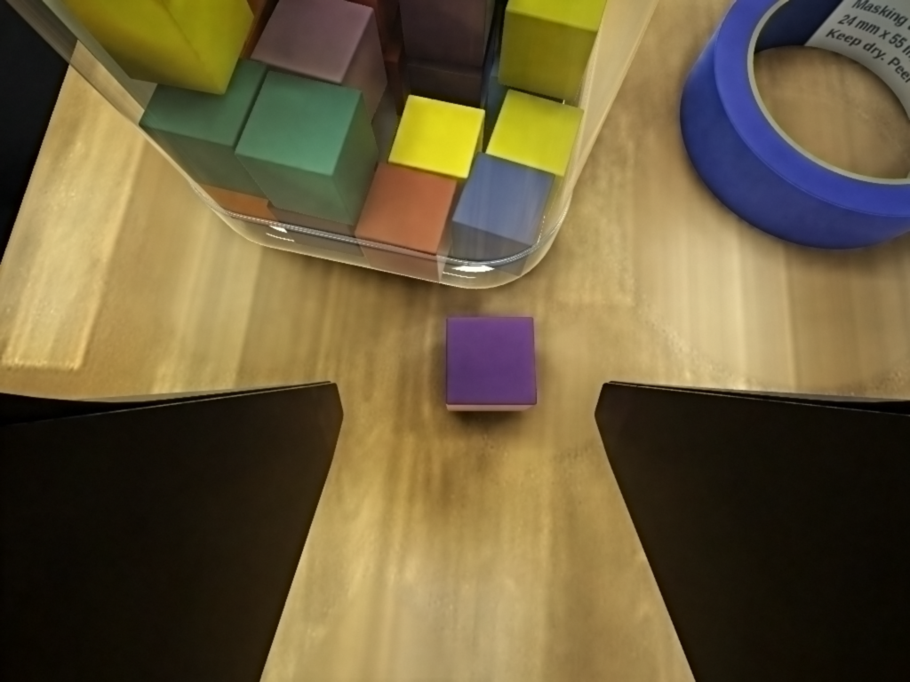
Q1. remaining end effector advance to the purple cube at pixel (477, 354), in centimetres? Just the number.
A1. 2.1

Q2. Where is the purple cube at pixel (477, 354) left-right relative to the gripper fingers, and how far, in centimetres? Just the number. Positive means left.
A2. -0.3

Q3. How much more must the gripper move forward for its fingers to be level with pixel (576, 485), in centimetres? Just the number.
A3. 0.7

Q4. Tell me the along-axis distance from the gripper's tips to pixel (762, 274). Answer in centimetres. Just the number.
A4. 6.3

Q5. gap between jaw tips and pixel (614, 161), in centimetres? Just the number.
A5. 11.8

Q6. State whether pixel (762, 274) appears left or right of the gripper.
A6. right

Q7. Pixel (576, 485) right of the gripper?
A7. yes

